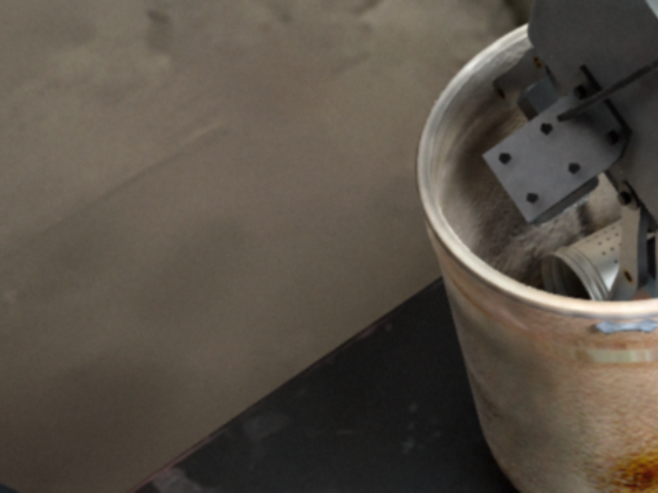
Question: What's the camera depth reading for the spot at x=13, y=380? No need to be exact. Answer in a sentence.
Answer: The spot at x=13, y=380 sits about 2.1 m away.

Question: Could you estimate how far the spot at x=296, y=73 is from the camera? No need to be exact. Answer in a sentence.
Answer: It's 2.3 m away.

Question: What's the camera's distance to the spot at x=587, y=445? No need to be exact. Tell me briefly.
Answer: Somewhere near 0.9 m.

